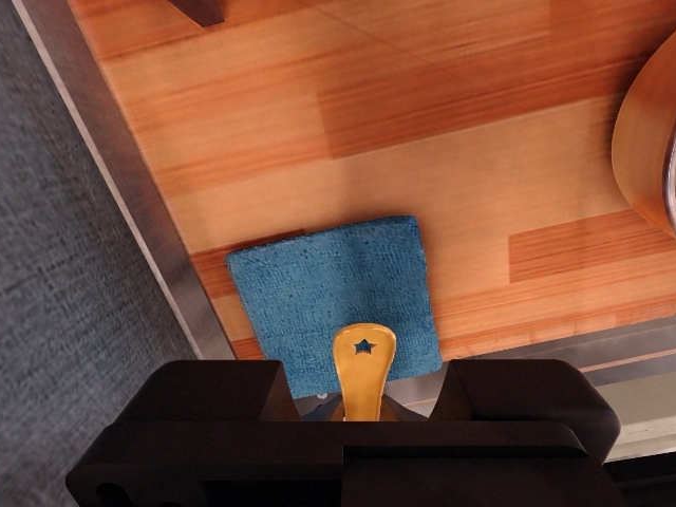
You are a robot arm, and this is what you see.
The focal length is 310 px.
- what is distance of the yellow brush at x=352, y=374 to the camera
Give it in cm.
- 14.4 centimeters.
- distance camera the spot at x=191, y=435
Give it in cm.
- 3.7 centimeters.
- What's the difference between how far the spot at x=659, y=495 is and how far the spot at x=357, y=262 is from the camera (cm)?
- 6.1 centimeters.
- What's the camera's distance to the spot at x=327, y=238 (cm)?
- 15.8 centimeters.
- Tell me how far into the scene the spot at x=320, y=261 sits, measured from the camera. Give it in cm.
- 16.3 centimeters.
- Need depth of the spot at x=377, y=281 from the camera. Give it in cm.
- 16.6 centimeters.
